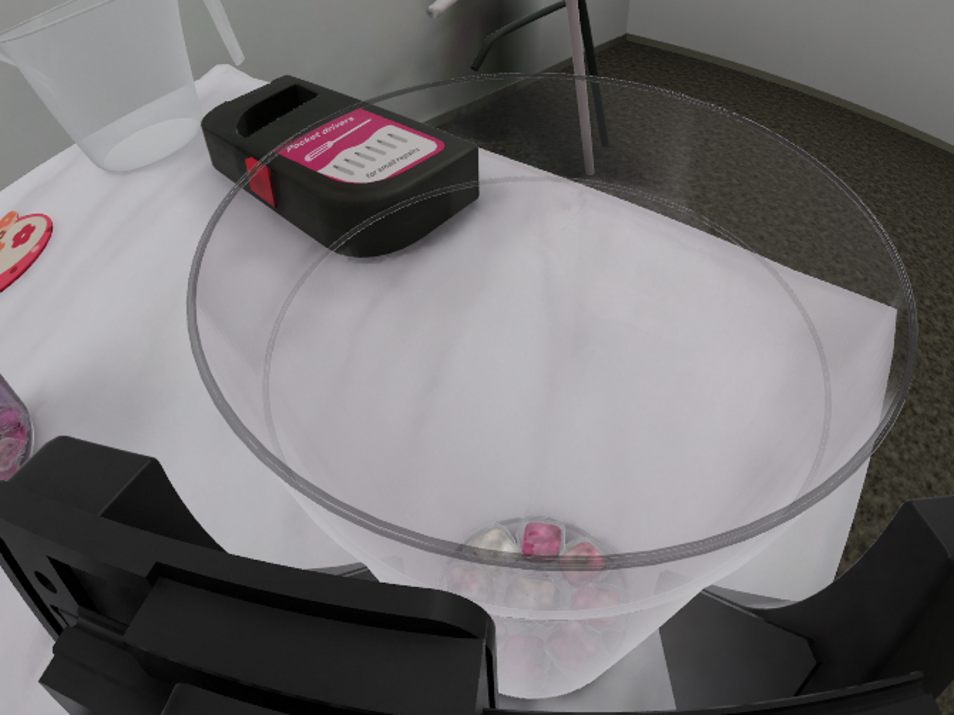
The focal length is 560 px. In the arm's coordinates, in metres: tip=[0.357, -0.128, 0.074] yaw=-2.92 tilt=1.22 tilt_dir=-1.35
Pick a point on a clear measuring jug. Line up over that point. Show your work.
Clear measuring jug: at (103, 60)
Where the gripper would land: (529, 595)
Offset right in the picture: about -0.328 m
Offset up in the picture: about 0.263 m
Picture right, in the arm's axes = (cos(yaw), sin(yaw)) = (cos(-2.92), sin(-2.92)) = (-0.976, -0.220)
Picture up, in the arm's axes = (-sin(yaw), cos(yaw)) = (0.220, -0.976)
Move = offset right * picture right + offset up * picture up = -0.328 * (-0.976, -0.220) + 0.263 * (0.220, -0.976) = (0.378, -0.185) m
Target = tip + move = (0.357, -0.128) + (0.378, -0.185) = (0.735, -0.313) m
Length of the move = sqrt(0.378^2 + (-0.185)^2) = 0.421 m
Lined up before the move (within 0.02 m)? 0.421 >= 0.02, so no
